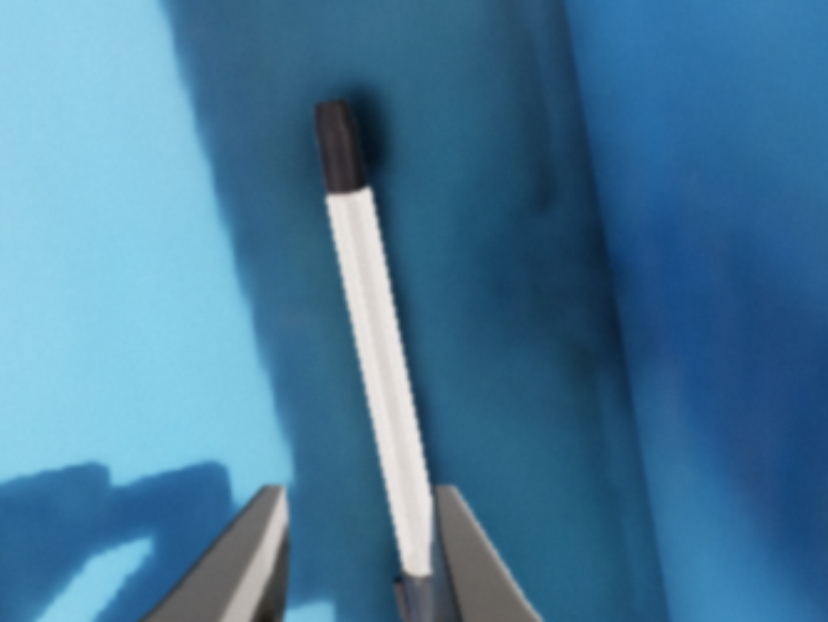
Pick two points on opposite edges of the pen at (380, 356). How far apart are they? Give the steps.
True span ≈ 9.2 cm
Edge pixels: (329, 100), (424, 574)
Span in the image = √((424 − 329)² + (574 − 100)²) = 483 px
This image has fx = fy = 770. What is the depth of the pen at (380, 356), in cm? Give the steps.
Distance from the camera = focal length × true span ÷ span in the image = 770 × 9.2 ÷ 483 = 14.7 cm
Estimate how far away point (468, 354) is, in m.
0.152
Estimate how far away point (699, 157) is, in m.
0.111
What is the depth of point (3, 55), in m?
0.134
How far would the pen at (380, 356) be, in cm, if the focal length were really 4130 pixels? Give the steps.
Distance from the camera = focal length × true span ÷ span in the image = 4130 × 9.2 ÷ 483 = 78.7 cm
